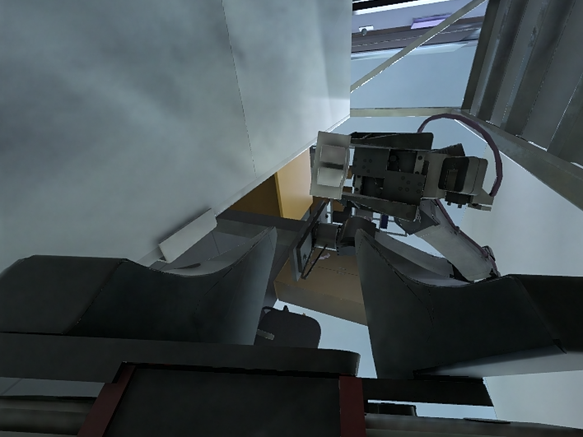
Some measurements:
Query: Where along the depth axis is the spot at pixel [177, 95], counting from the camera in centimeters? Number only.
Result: 18.3
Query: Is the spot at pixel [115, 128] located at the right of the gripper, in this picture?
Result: no
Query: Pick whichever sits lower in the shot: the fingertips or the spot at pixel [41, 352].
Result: the spot at pixel [41, 352]
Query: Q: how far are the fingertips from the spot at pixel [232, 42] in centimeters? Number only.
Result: 23.0
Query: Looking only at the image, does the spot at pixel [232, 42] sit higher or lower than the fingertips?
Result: higher
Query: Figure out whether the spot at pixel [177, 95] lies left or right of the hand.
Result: left
